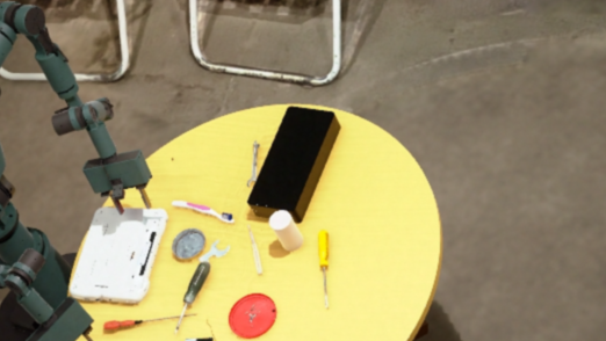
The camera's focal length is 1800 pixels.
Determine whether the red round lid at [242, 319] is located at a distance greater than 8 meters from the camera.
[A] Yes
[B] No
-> B
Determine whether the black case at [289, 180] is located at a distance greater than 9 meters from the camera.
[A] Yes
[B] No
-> B
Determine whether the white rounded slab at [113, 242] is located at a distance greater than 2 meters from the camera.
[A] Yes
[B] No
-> A
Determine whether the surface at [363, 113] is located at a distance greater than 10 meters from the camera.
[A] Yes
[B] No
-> B
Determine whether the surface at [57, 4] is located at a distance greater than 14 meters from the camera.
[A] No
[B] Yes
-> A
